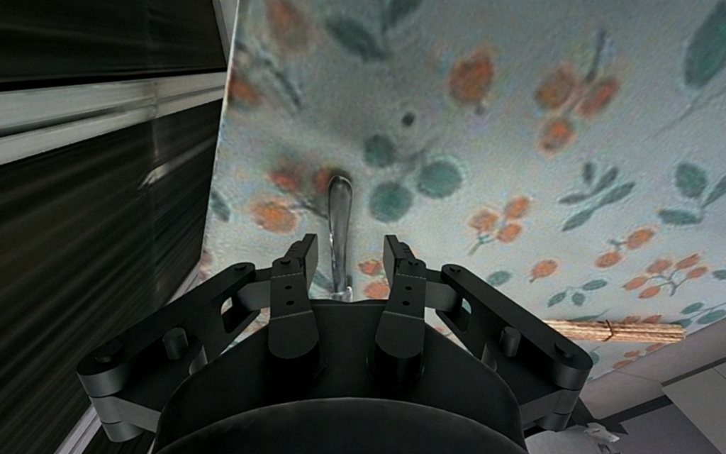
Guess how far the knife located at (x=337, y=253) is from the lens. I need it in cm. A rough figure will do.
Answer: It's roughly 18cm from the lens.
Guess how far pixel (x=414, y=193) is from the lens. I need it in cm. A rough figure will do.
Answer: It's roughly 17cm from the lens.
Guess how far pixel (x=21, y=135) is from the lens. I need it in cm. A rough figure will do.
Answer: It's roughly 24cm from the lens.
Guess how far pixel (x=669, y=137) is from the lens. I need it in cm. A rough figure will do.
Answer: It's roughly 16cm from the lens.
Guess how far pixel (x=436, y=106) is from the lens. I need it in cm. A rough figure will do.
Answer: It's roughly 14cm from the lens.
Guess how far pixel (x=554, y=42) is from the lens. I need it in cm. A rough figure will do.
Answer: It's roughly 13cm from the lens.
